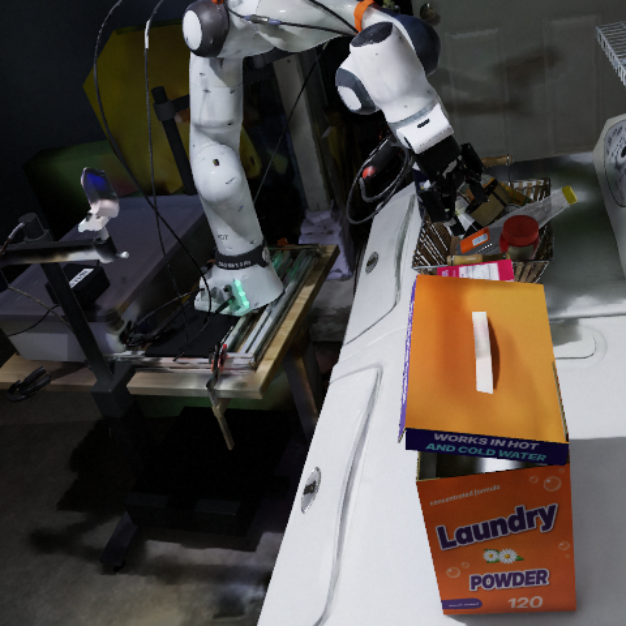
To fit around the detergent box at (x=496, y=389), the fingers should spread 0.155 metres.
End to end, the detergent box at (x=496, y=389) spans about 0.394 metres.
